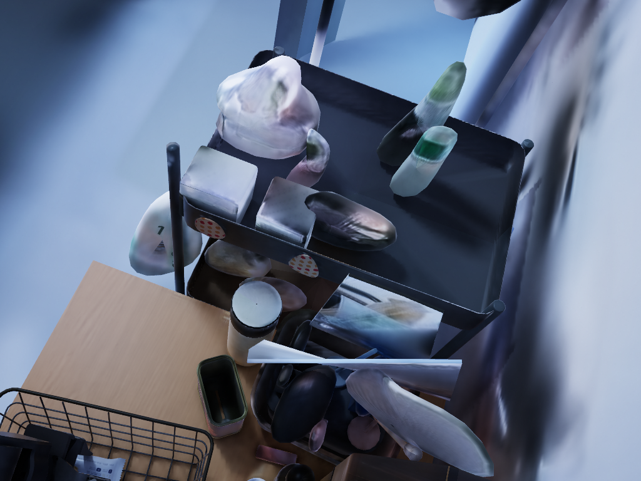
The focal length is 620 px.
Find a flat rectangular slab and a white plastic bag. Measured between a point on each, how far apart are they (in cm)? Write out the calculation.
Flat rectangular slab: pixel (403, 317), depth ≈ 74.3 cm
White plastic bag: pixel (265, 118), depth ≈ 77.2 cm
Difference in the image plane ≈ 29.7 cm
Depth difference = 77.2 - 74.3 = 2.9 cm
Distance = √(difference in the image plane² + depth difference²) = √(29.7² + 2.9²) = 29.8 cm
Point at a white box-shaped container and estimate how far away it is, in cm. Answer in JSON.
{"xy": [230, 191], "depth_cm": 77.4}
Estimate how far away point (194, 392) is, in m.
0.945
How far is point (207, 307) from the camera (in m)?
1.012
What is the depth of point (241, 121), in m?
0.789
